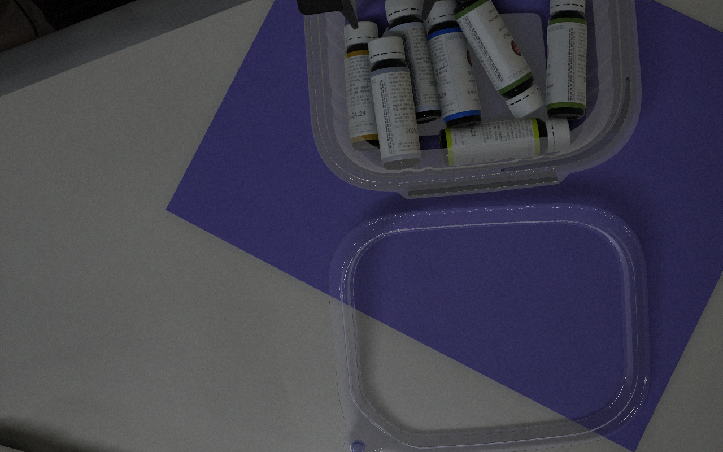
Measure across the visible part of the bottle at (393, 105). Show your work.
Actual size: about 2.4 cm
Endpoints: (374, 108), (413, 103)
Size in the image = sqrt((413 - 374)^2 + (108 - 103)^2) = 39 px
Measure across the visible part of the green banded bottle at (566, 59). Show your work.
Actual size: about 2.4 cm
Endpoints: (546, 59), (586, 60)
Size in the image = sqrt((586 - 546)^2 + (60 - 59)^2) = 40 px
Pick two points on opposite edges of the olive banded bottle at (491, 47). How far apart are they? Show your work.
Actual size: about 2.4 cm
Endpoints: (476, 56), (511, 36)
Size in the image = sqrt((511 - 476)^2 + (56 - 36)^2) = 40 px
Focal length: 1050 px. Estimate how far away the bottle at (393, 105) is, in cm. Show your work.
Depth = focal length * actual size / size in the image = 1050 * 2.4 / 39 = 64.6 cm
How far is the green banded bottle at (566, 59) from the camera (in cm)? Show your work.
Depth = focal length * actual size / size in the image = 1050 * 2.4 / 40 = 63.0 cm
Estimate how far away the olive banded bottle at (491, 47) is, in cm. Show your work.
Depth = focal length * actual size / size in the image = 1050 * 2.4 / 40 = 63.0 cm
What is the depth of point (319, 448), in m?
0.652
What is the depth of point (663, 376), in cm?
64.4
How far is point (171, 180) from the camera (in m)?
0.672
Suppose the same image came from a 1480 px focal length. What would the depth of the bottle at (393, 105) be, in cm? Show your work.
Depth = focal length * actual size / size in the image = 1480 * 2.4 / 39 = 91.1 cm
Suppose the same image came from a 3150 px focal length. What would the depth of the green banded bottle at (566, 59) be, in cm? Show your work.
Depth = focal length * actual size / size in the image = 3150 * 2.4 / 40 = 189.0 cm
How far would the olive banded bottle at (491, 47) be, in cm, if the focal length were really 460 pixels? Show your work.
Depth = focal length * actual size / size in the image = 460 * 2.4 / 40 = 27.6 cm
